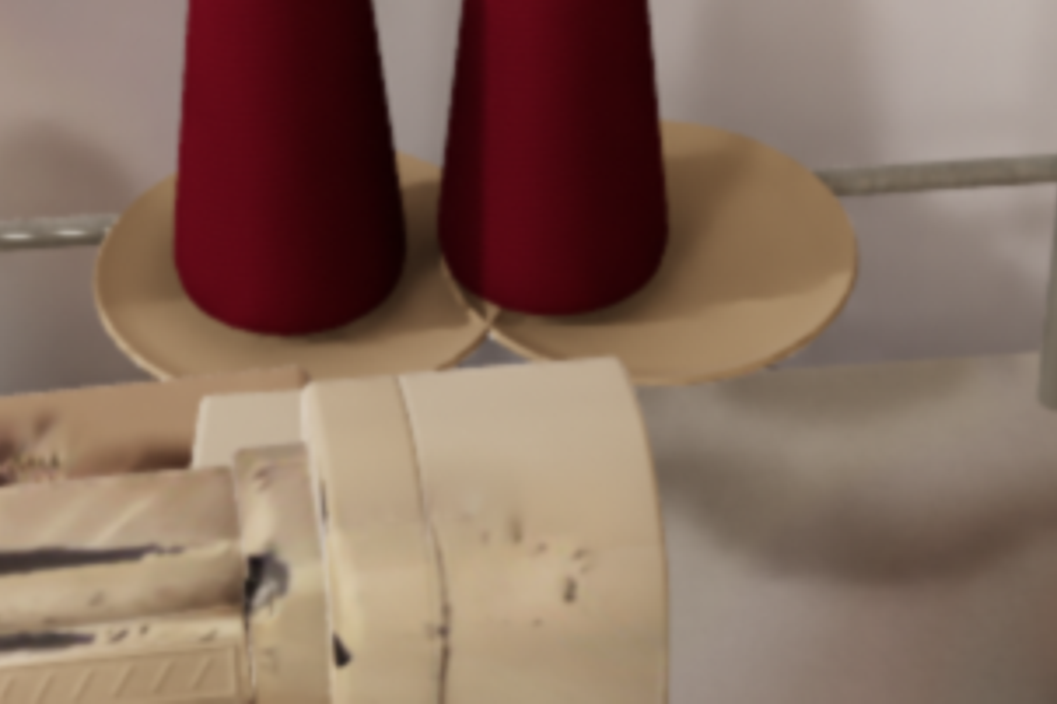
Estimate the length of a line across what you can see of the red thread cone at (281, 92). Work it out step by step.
Actual size ~ 5.0 cm
Edges: (182, 92), (384, 92)
Size in pixels = 384 - 182 = 202 px
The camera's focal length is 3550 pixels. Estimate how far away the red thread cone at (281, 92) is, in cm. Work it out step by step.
Depth = focal length * actual size / size in pixels = 3550 * 5.0 / 202 = 87.9 cm
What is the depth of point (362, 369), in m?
0.888
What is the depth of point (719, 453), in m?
1.000
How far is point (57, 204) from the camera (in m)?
1.046
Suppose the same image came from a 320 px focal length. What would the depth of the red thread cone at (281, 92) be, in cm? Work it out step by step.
Depth = focal length * actual size / size in pixels = 320 * 5.0 / 202 = 7.9 cm
